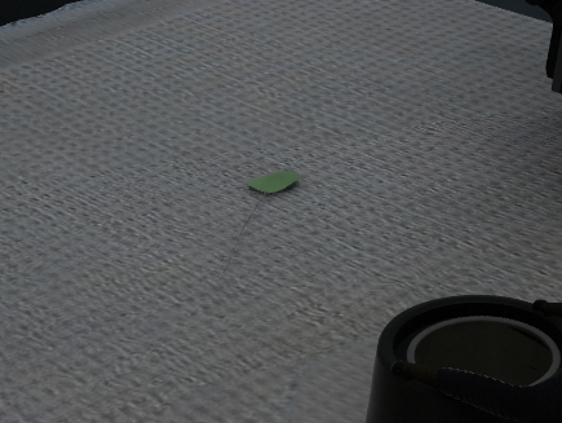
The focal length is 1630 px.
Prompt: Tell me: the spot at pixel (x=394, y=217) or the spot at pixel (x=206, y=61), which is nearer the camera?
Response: The spot at pixel (x=394, y=217).

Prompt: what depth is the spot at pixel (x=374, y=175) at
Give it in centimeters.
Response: Approx. 90.3 centimetres.

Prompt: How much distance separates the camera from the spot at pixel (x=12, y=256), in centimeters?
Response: Approx. 83.9 centimetres.

